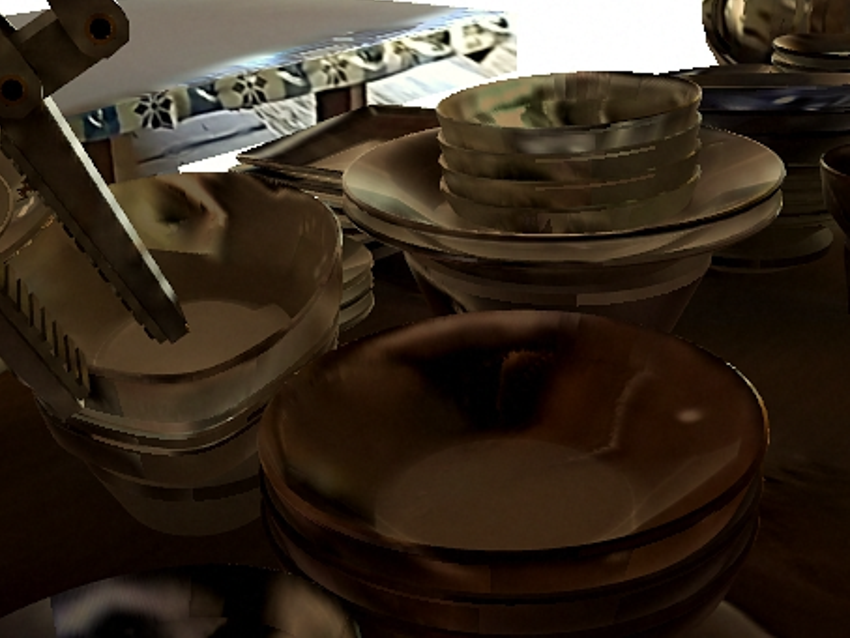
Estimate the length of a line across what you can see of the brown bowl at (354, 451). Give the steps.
True size: about 13.0 cm
Edges: (258, 452), (765, 452)
Size in pixels = 765 - 258 = 507 px
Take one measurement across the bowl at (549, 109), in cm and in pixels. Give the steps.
True size: about 11.4 cm
Edges: (436, 112), (696, 112)
Size in pixels = 696 - 436 = 260 px
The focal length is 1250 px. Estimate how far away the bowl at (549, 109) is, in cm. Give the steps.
Distance = focal length * true size / size in pixels = 1250 * 11.4 / 260 = 54.8 cm
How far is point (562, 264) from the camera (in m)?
0.462
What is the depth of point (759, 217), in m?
0.504
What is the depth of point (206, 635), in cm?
27.3
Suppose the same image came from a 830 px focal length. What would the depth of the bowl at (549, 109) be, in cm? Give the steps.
Distance = focal length * true size / size in pixels = 830 * 11.4 / 260 = 36.4 cm
